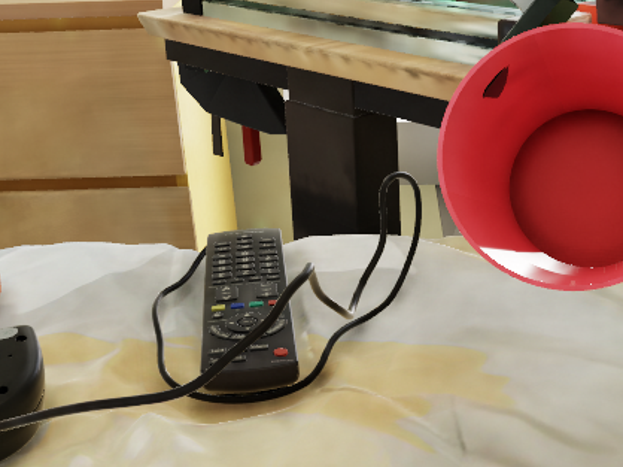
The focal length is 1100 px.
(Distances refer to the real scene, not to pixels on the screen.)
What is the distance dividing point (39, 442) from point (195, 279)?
0.201 m

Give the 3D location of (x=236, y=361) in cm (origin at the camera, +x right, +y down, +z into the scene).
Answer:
(-3.8, 6.4, 56.3)

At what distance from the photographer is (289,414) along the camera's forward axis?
1.768 feet

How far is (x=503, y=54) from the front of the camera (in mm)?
316

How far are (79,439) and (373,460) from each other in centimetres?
15.1

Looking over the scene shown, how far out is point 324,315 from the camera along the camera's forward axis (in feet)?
2.152

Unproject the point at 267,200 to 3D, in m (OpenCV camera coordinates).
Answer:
(-0.083, -0.063, 2.099)

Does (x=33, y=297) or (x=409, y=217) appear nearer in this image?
(x=33, y=297)

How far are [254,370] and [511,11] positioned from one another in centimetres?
39.1

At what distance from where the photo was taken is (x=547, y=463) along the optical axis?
47.3 cm

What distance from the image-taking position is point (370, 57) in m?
0.875

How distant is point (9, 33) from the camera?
60.00 inches

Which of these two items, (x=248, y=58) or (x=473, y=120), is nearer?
(x=473, y=120)

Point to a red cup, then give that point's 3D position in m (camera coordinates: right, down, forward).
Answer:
[599,188], at (0.100, -0.015, 0.378)

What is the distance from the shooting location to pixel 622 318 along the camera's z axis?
0.598 m

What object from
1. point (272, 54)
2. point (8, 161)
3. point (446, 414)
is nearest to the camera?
point (446, 414)

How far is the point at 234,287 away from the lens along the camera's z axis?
25.61 inches

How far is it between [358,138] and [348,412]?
45.3cm
